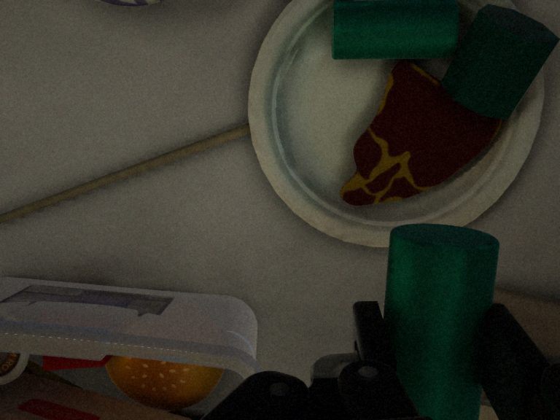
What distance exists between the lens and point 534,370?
12.5cm

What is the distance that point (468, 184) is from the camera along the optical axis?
317 mm

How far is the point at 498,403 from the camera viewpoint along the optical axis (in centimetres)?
14.3

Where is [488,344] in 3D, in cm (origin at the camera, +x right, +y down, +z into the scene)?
(5.5, 3.5, 15.1)

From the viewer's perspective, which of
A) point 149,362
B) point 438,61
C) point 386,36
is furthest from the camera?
point 149,362

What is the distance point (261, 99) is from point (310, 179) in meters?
0.052

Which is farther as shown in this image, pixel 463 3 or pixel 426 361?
pixel 463 3

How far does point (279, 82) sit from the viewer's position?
30.6cm

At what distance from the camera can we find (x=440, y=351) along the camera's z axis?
0.497ft

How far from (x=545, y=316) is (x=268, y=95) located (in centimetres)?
18.9

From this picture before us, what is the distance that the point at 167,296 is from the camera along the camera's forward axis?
1.090ft

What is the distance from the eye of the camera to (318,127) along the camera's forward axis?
0.320m

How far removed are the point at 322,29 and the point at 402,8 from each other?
0.146 feet

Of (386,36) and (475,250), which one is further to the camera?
(386,36)

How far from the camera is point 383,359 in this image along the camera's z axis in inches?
5.04

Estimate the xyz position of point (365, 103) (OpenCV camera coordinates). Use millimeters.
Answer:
(47, -58, 316)

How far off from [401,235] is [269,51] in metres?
0.170
